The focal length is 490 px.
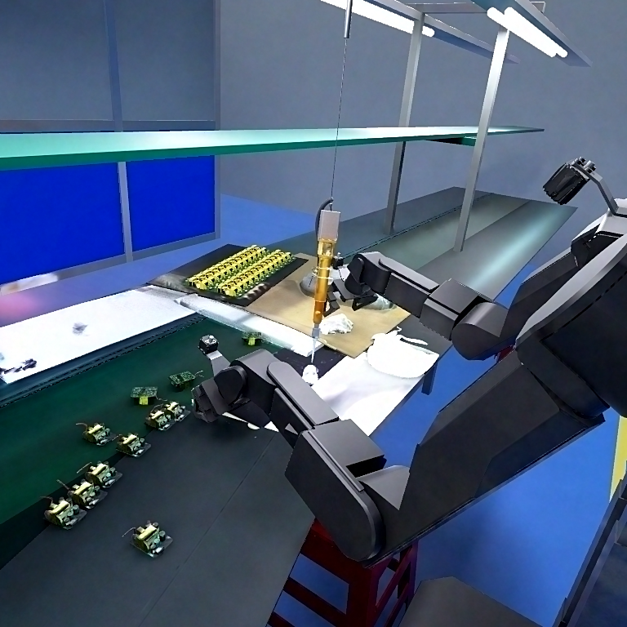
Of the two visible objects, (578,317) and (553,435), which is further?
(553,435)

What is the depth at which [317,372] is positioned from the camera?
3.679ft

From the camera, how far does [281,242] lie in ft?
6.736

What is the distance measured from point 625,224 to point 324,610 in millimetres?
1021

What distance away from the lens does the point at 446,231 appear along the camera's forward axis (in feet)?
8.146

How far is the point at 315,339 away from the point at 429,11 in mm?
1625

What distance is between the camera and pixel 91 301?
1.369 meters

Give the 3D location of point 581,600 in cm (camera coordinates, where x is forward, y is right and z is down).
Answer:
(68.6, 37.8, 40.4)

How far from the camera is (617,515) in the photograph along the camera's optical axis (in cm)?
68.7

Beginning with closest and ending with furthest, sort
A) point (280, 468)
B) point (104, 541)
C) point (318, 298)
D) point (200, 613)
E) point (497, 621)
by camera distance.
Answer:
point (200, 613) → point (104, 541) → point (280, 468) → point (318, 298) → point (497, 621)

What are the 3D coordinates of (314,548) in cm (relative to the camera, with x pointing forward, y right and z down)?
(107.8, 0.3, 51.9)

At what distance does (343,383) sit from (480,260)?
1.224m

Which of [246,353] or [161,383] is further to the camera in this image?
[246,353]

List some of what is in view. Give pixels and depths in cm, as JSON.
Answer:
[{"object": "orange glue dispenser", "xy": [330, 228], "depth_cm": 91.5}, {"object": "circuit board", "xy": [91, 435], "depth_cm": 84.1}, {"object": "white strip", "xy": [213, 312], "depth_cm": 133.1}]

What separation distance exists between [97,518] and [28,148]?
1.709 feet

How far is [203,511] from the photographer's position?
72.6 centimetres

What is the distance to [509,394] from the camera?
445mm

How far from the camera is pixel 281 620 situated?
119.9 centimetres
